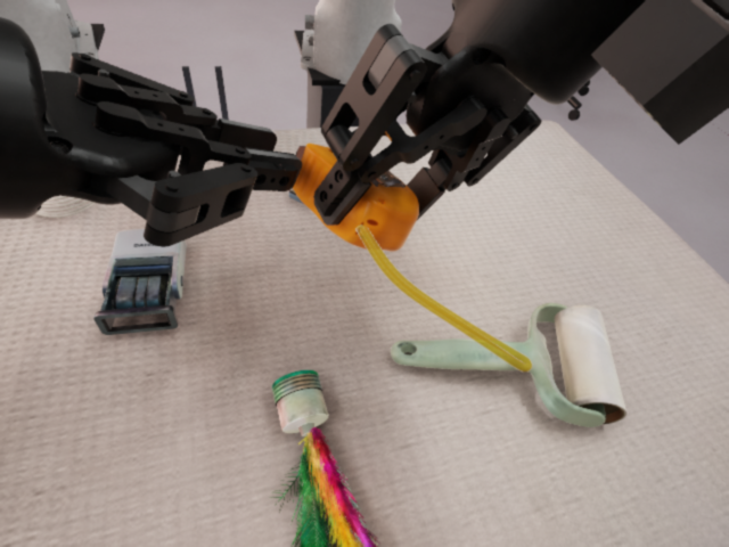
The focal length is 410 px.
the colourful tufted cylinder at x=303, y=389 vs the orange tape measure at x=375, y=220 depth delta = 7.4 cm
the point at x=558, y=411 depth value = 34.1 cm
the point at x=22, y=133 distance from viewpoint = 13.9 cm
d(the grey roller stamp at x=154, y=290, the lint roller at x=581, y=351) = 37.5 cm
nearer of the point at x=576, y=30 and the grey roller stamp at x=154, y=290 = the point at x=576, y=30
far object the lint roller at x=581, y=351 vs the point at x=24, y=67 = the lint roller at x=581, y=351
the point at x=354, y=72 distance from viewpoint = 18.1 cm
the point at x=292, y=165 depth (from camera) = 24.3 cm
